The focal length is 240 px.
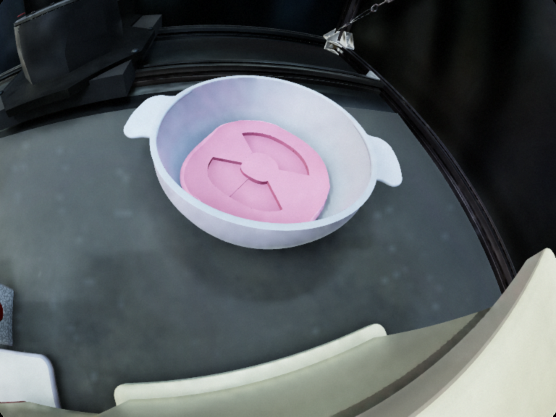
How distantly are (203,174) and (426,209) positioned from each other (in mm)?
191

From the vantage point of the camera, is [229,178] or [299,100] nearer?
[229,178]

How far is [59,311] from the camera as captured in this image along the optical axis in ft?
0.284

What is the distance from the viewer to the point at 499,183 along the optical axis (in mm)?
178

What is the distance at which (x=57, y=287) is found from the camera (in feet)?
0.306

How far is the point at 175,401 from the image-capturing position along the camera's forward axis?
0.069 meters

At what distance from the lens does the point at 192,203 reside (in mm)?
84

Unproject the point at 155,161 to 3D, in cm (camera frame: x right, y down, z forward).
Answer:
(-5.2, -2.0, 9.1)

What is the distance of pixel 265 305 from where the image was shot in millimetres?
121

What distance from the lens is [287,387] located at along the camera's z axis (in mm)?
69

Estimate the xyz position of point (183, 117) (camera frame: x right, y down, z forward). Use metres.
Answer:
(-0.059, -0.057, 0.133)

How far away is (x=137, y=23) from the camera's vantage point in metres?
0.242

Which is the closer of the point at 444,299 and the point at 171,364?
the point at 171,364

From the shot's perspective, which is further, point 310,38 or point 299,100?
point 310,38

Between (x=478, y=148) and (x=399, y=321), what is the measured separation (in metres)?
0.217

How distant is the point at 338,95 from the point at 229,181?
8.29 inches

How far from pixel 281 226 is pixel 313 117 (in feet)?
0.355
